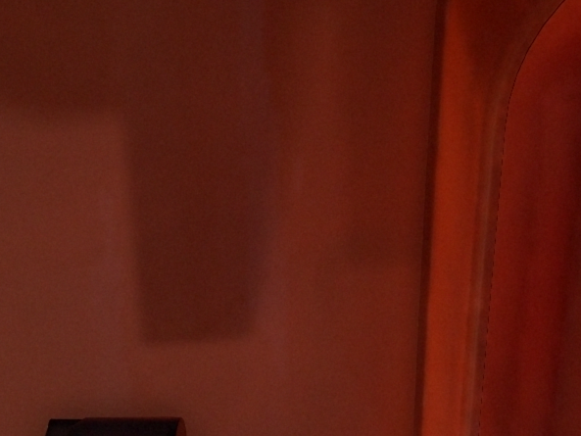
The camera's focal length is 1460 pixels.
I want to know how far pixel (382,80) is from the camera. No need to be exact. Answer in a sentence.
Looking through the camera, pixel (382,80) is about 4 inches away.
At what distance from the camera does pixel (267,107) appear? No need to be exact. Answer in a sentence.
Relative to the camera, pixel (267,107) sits at a depth of 4 inches.
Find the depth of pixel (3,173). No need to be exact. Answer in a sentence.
Along the camera's viewing axis, pixel (3,173) is 4 inches out.
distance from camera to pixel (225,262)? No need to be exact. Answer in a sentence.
The distance from the camera to pixel (225,262) is 4 inches.
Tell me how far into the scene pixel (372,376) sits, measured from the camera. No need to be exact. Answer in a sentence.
The range from the camera to pixel (372,376) is 4 inches.
